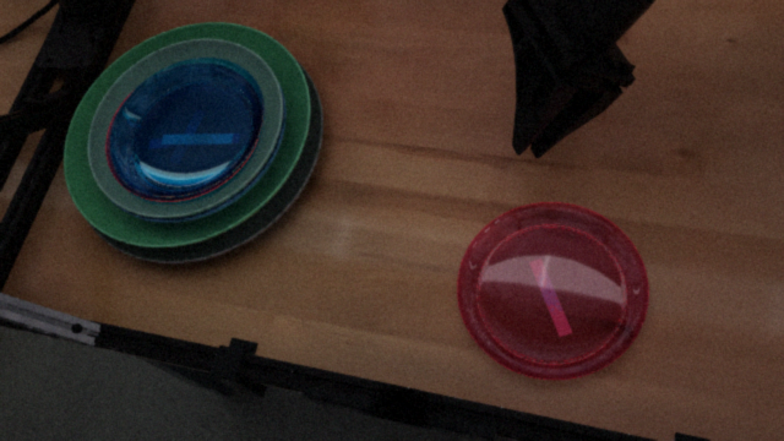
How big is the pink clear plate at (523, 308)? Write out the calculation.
True span ≈ 15.8 cm
Edge pixels: (457, 290), (648, 290)
Span in pixels = 648 - 457 = 191 px
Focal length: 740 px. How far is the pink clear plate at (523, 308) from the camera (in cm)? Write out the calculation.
Depth = focal length * true span / span in pixels = 740 * 15.8 / 191 = 61.2 cm
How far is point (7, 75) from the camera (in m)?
0.86
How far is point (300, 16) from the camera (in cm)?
81.6
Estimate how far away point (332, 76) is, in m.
0.77
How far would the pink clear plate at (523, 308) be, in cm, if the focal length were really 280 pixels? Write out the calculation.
Depth = focal length * true span / span in pixels = 280 * 15.8 / 191 = 23.2 cm
